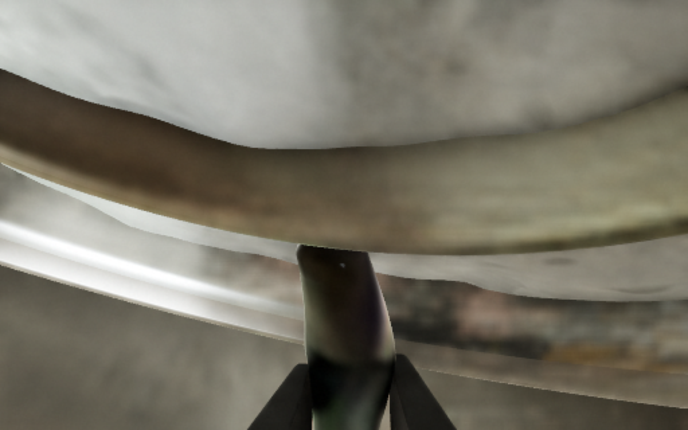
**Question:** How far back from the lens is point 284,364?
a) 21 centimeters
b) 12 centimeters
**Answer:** a

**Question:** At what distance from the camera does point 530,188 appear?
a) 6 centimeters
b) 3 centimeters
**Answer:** a

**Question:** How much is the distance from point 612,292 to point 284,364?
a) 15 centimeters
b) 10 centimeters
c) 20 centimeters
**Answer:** a

